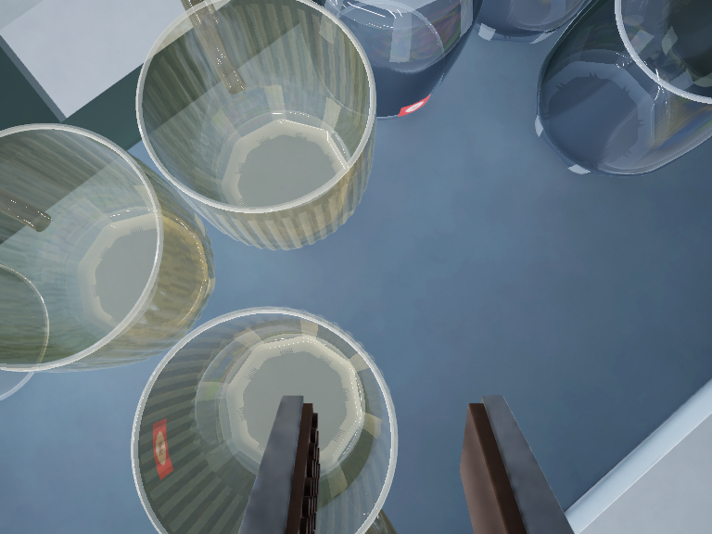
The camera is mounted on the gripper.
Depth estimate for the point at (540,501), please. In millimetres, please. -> 80 mm
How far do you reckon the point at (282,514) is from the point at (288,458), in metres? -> 0.011 m
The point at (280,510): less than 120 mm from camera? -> yep
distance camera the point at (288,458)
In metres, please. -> 0.088 m
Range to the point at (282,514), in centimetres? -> 7.8 cm
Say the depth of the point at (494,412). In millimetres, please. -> 98 mm
